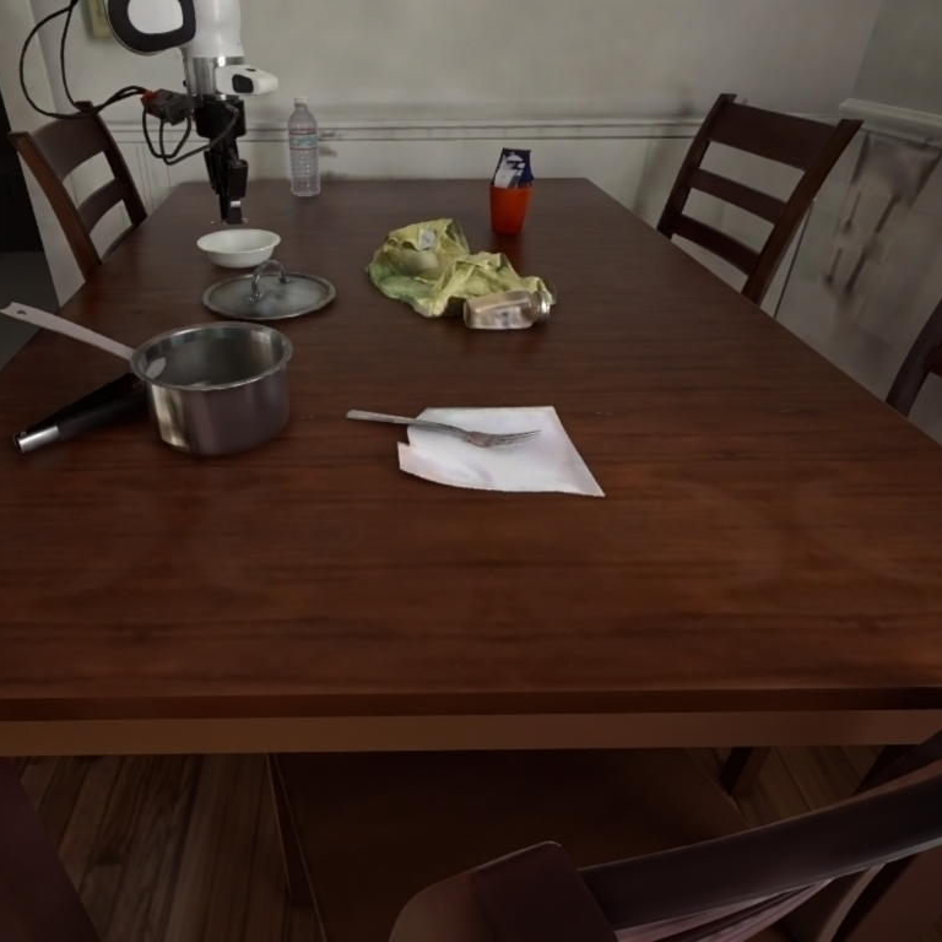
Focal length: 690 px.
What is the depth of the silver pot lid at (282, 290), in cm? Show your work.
Actual size ≈ 19.0 cm
Edge pixels: (207, 290), (334, 290)
Apparent size = 334 − 207 = 127 px
Distance = focal length × actual size / apparent size = 690 × 19.0 / 127 = 103.2 cm
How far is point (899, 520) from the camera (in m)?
0.576
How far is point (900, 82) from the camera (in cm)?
145.3
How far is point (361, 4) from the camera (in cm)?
150.3
